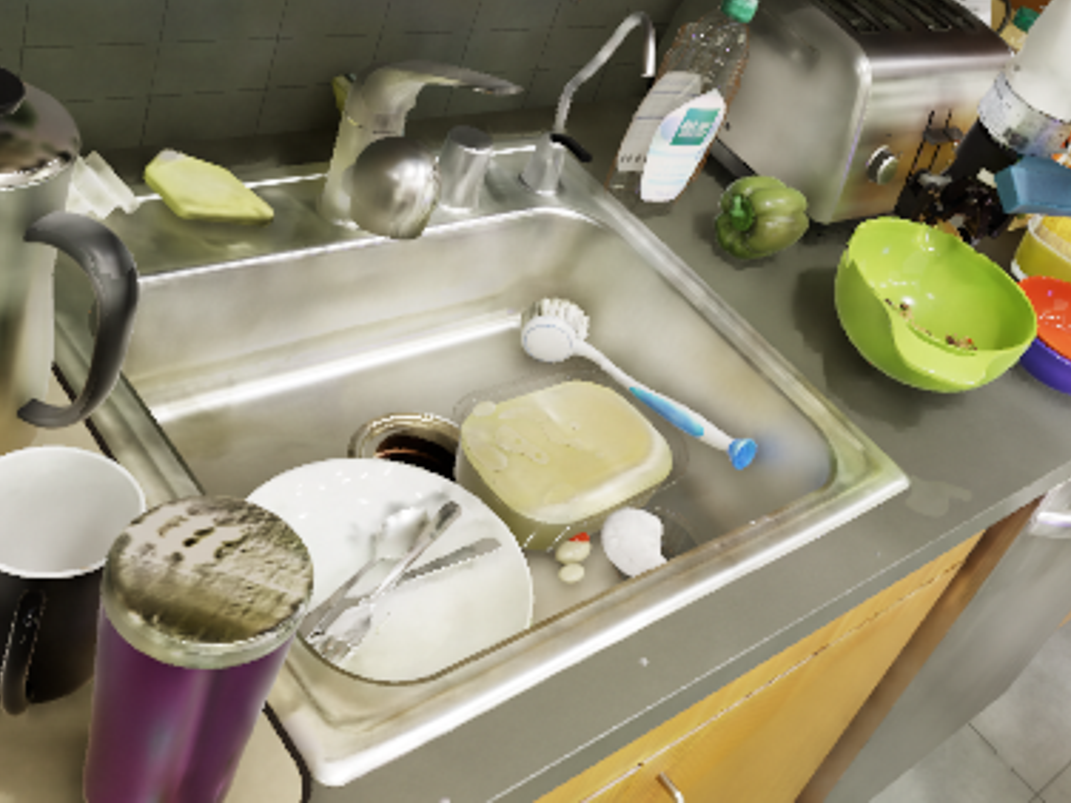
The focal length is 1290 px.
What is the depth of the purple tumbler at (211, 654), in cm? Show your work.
Actual span ≈ 7.4 cm
Edges: (97, 643), (284, 661)
Span in pixels = √((284 − 97)² + (661 − 643)²) = 188 px
Distance from the camera = focal length × actual span ÷ span in pixels = 1290 × 7.4 ÷ 188 = 50.8 cm
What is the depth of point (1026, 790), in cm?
200.3
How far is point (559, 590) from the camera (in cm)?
99.9
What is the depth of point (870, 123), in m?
1.244
